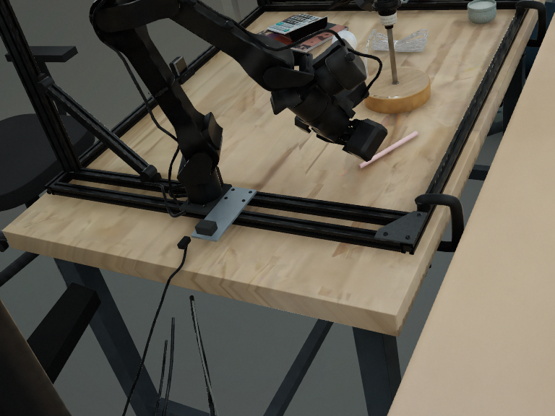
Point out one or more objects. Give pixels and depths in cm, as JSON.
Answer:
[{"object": "bundled clear lamp cord", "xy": [407, 46], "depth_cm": 150.3}, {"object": "grey green cup", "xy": [481, 10], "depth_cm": 154.6}, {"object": "pink stick", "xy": [398, 144], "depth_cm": 121.0}, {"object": "lamp stand", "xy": [407, 84], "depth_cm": 133.3}]

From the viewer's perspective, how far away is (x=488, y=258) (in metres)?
0.930

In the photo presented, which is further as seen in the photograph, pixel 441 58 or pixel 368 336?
pixel 441 58

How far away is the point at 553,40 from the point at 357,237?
75.5 cm

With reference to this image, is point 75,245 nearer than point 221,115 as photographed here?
Yes

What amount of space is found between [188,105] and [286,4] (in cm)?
94.4

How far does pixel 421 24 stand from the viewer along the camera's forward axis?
1.641 metres

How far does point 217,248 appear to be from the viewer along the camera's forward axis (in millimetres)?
1077

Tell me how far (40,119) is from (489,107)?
86.8 cm

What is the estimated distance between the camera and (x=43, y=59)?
7.115 feet

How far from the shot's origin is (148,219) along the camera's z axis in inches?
46.51

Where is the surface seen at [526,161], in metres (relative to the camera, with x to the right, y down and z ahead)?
(0.415, -0.078, 1.096)

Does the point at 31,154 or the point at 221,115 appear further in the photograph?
the point at 31,154

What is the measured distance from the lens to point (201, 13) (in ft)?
3.096

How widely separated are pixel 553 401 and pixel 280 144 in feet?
2.407

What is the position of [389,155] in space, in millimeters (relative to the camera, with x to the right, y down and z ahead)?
(203, -95, 1198)

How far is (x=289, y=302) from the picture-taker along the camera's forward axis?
38.41 inches

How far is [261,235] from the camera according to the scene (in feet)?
3.552
